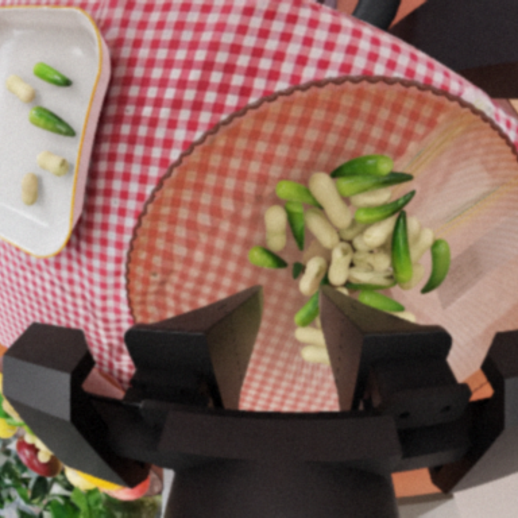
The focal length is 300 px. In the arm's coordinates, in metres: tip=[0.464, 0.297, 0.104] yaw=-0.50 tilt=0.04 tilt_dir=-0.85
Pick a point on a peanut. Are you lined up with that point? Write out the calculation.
Peanut: at (273, 240)
Spot straight below the gripper: (289, 232)
Gap right in the image ~ -0.012 m
Gap up in the image ~ 0.000 m
Image right, in the arm's axes = (cos(yaw), sin(yaw)) = (cos(-0.50), sin(-0.50)) = (0.878, -0.479)
Image up, in the arm's axes = (-sin(yaw), cos(yaw)) = (0.479, 0.878)
Move = gap right * image right + gap up * image up = -0.012 * (0.878, -0.479) + 0.000 * (0.479, 0.878) = (-0.011, 0.006) m
Goal = tip + move = (0.464, 0.297) + (-0.011, 0.006) = (0.453, 0.303) m
Distance to move = sqrt((-0.011)**2 + 0.006**2) = 0.013 m
Lined up (within 0.02 m)? 0.013 < 0.02, so yes
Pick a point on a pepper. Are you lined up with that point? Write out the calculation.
Pepper: at (404, 270)
Spot straight below the gripper: (289, 232)
Gap right in the image ~ 0.082 m
Gap up in the image ~ -0.019 m
Image right, in the arm's axes = (cos(yaw), sin(yaw)) = (cos(-0.50), sin(-0.50)) = (0.878, -0.479)
Image up, in the arm's axes = (-sin(yaw), cos(yaw)) = (0.479, 0.878)
Move = gap right * image right + gap up * image up = 0.082 * (0.878, -0.479) + (-0.019) * (0.479, 0.878) = (0.063, -0.056) m
Goal = tip + move = (0.464, 0.297) + (0.063, -0.056) = (0.527, 0.241) m
Distance to move = sqrt(0.063**2 + (-0.056)**2) = 0.084 m
Lined up (within 0.02 m)? 0.084 >= 0.02, so no
